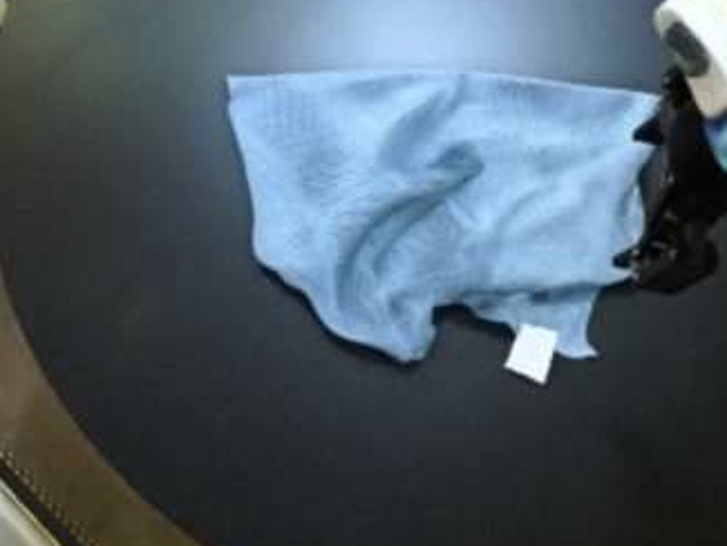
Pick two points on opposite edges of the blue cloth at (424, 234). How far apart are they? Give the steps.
True size ≈ 28.7 cm
Edge pixels: (408, 359), (446, 69)
Size in the image = sqrt((446 - 408)^2 + (359 - 69)^2) = 292 px
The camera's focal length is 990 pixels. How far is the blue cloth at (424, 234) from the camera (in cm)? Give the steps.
Distance = focal length * true size / size in the image = 990 * 28.7 / 292 = 97.3 cm
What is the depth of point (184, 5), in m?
1.043
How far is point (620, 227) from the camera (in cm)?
90.9
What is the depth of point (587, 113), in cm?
94.8
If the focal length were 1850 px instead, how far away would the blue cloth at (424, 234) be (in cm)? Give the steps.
Distance = focal length * true size / size in the image = 1850 * 28.7 / 292 = 181.8 cm
